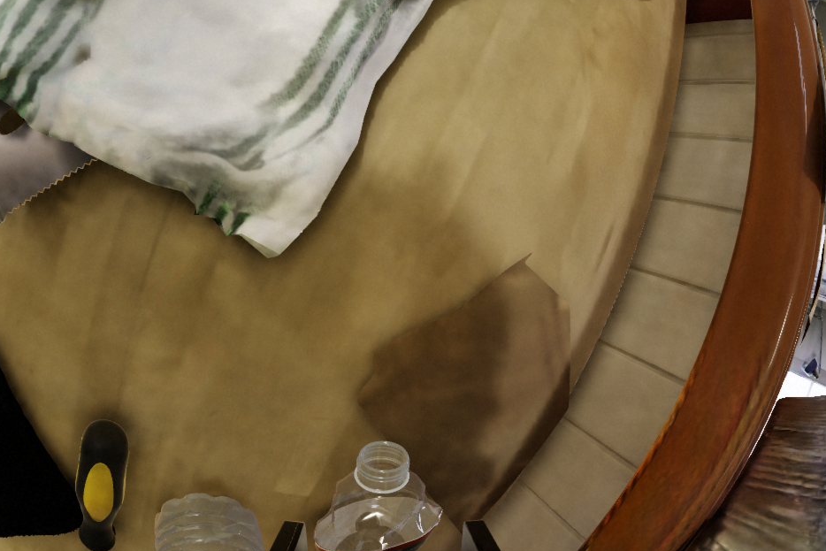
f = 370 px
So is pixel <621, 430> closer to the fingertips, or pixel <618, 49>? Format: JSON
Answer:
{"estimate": "pixel <621, 430>"}
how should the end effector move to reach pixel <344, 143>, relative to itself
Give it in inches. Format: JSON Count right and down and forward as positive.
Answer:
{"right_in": -0.6, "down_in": -5.8, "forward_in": 0.5}
